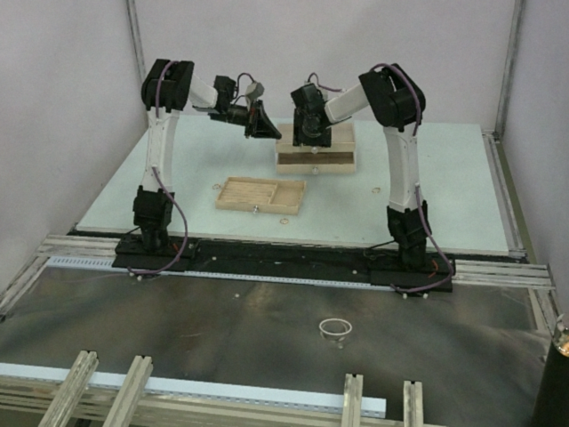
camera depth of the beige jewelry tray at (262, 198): 1.72 m
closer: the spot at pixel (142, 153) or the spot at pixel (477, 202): the spot at pixel (477, 202)
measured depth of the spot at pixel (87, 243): 1.60 m
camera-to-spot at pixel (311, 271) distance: 1.47 m
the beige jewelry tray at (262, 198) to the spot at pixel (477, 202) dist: 0.58 m
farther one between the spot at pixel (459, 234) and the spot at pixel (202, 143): the spot at pixel (202, 143)
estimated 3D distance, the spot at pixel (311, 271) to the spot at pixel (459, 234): 0.39 m
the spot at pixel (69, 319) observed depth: 1.37 m
